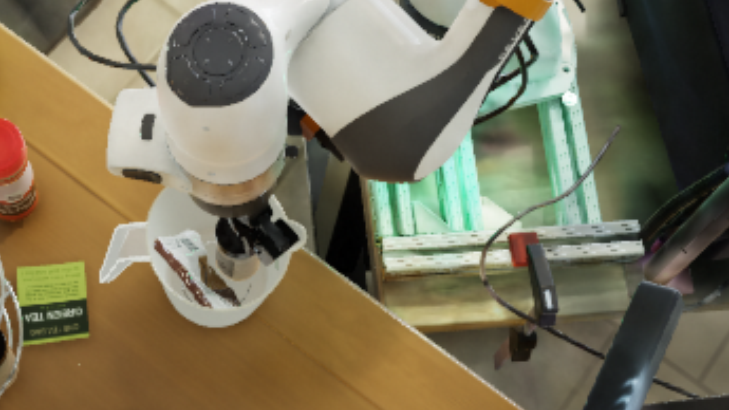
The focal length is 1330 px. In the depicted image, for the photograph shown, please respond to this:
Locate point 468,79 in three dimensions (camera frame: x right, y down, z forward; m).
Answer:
(0.066, -0.080, 0.856)

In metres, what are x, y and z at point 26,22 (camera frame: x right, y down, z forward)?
(-0.602, -0.326, 2.323)

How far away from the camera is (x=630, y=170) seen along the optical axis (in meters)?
1.488

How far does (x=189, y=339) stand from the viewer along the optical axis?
1263 millimetres

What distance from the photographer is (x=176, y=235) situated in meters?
1.249

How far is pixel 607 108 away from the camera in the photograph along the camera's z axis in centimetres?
151.1

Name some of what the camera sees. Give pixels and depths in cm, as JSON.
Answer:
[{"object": "snack packet", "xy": [201, 275], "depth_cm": 125.8}, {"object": "green tea packet", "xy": [39, 286], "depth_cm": 126.2}]

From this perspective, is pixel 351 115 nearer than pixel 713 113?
Yes

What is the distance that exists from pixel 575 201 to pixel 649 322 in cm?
37.4

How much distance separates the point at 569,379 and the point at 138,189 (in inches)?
43.46

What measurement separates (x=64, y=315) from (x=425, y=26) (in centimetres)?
45.2

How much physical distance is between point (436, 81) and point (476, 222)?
564mm

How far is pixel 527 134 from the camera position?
1.490 meters

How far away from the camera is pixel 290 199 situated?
226.9cm

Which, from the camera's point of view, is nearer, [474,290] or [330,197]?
[474,290]

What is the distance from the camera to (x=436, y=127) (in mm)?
860

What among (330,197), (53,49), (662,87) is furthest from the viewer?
(53,49)

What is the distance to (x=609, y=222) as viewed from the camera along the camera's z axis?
55.98 inches
